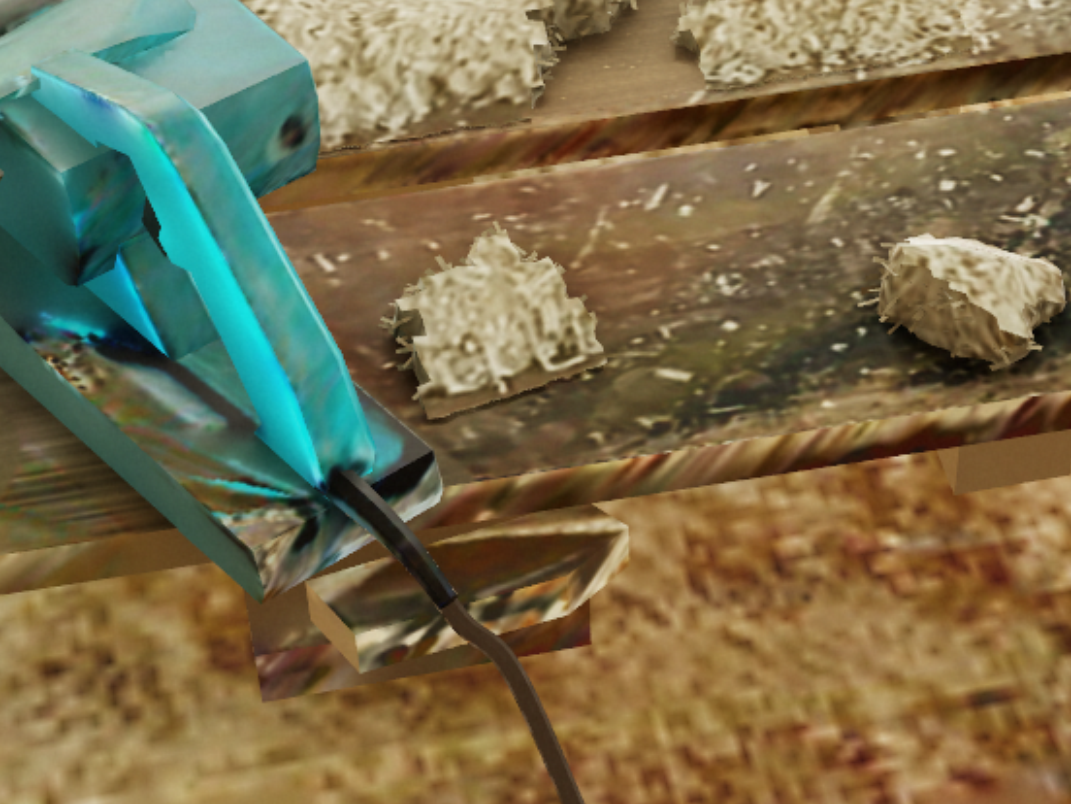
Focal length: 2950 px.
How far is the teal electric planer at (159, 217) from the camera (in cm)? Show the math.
Real size ≈ 17.3 cm
Edges: (23, 387), (296, 49)
Apparent size = sqrt((296 - 23)^2 + (387 - 49)^2) = 434 px
Distance from the camera = focal length * real size / apparent size = 2950 * 17.3 / 434 = 117.6 cm
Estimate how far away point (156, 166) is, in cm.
108.4
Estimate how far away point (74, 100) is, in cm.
111.3
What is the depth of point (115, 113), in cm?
108.9
